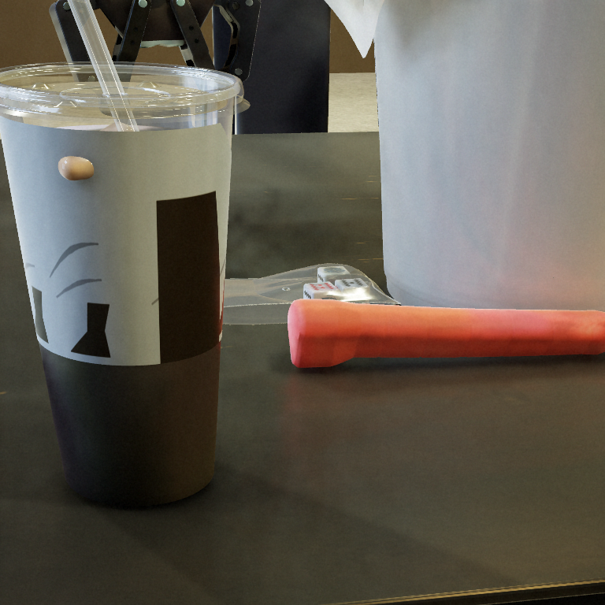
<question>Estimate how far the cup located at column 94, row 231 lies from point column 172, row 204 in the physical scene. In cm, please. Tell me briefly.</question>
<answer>Looks like 2.8cm.</answer>
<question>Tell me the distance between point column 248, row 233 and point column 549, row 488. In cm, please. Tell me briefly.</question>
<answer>About 38.2cm.</answer>
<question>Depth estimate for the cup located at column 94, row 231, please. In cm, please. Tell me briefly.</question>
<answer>Around 38.9cm.</answer>
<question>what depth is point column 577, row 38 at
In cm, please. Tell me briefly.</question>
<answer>Looks like 54.5cm.</answer>
